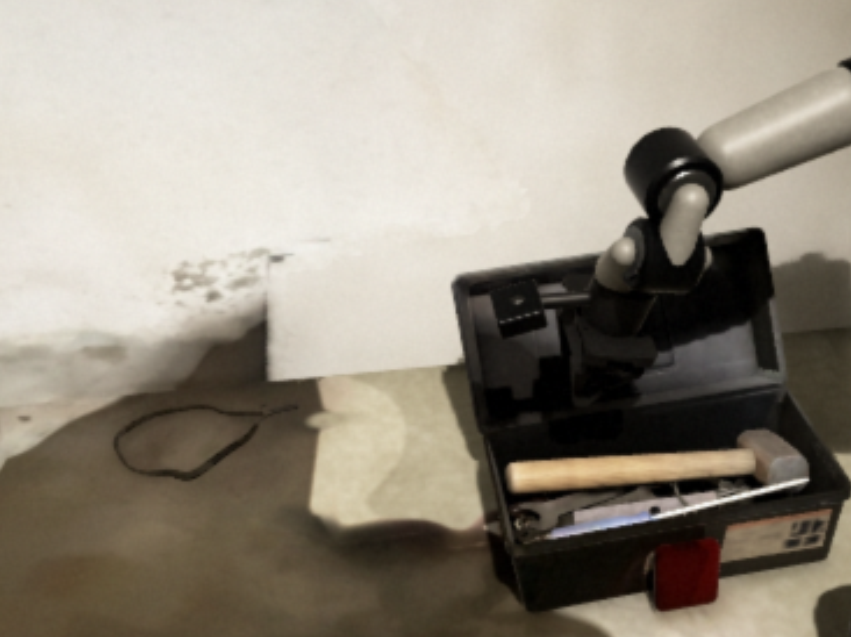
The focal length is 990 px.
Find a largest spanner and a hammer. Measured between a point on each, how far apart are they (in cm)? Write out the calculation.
Largest spanner: at (577, 503), depth ≈ 100.8 cm
Hammer: at (526, 477), depth ≈ 97.1 cm
Offset in the image plane ≈ 6.1 cm
Depth offset = 100.8 - 97.1 = 3.7 cm
Total distance = √(offset in the image plane² + depth offset²) = √(6.1² + 3.7²) = 7.1 cm
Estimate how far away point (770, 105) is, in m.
0.747
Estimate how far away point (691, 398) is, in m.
1.037
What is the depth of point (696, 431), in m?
1.056
